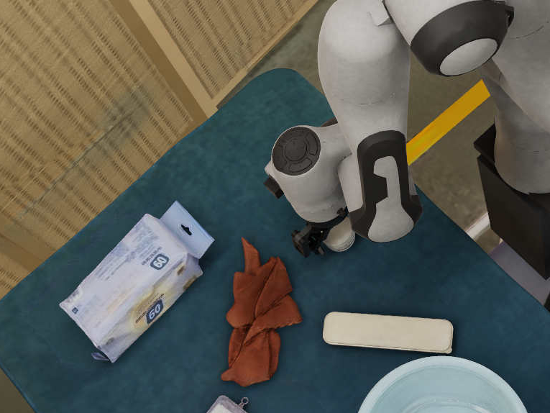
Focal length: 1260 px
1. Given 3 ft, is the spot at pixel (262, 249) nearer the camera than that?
No
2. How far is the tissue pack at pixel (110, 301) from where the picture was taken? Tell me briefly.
Looks like 6.5 ft.
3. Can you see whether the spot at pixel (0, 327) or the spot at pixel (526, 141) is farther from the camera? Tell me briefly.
The farther one is the spot at pixel (0, 327).
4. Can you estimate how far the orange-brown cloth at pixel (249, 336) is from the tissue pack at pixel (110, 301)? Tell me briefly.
roughly 0.7 ft
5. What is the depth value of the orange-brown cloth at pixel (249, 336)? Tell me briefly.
The camera is 6.5 ft from the orange-brown cloth at pixel (249, 336).
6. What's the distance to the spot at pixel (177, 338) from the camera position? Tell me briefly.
The spot at pixel (177, 338) sits about 6.6 ft away.
